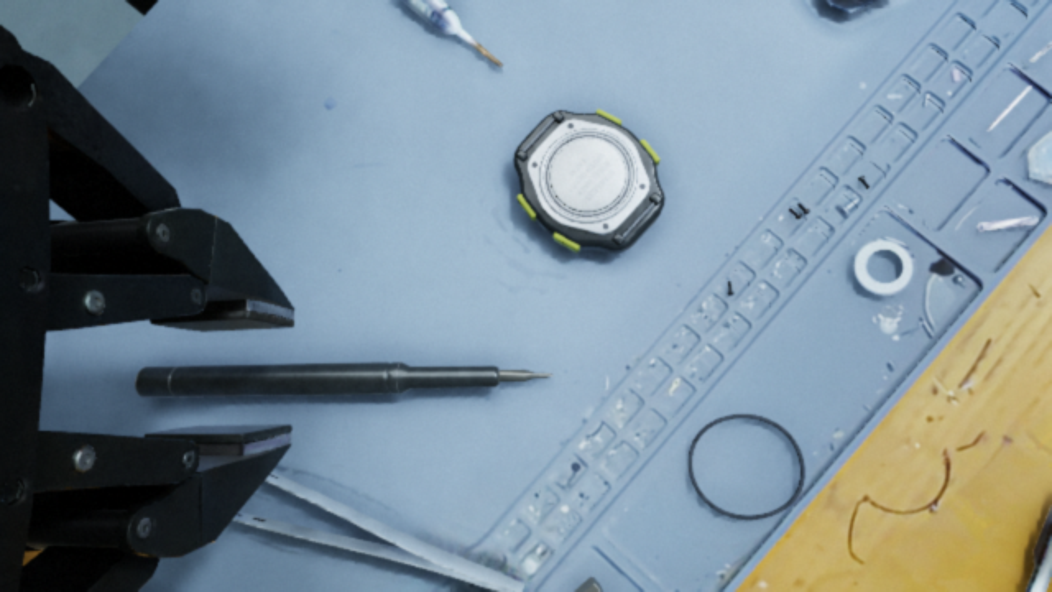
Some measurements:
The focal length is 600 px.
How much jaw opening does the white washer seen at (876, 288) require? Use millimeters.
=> 17 millimetres.
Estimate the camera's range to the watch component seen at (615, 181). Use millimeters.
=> 185 millimetres.
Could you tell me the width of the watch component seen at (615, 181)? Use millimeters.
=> 36 millimetres.
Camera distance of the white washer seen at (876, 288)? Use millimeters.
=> 181 millimetres.
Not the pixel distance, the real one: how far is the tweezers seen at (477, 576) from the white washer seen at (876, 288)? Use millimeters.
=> 147 millimetres.
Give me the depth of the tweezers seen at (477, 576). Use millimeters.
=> 176 millimetres.
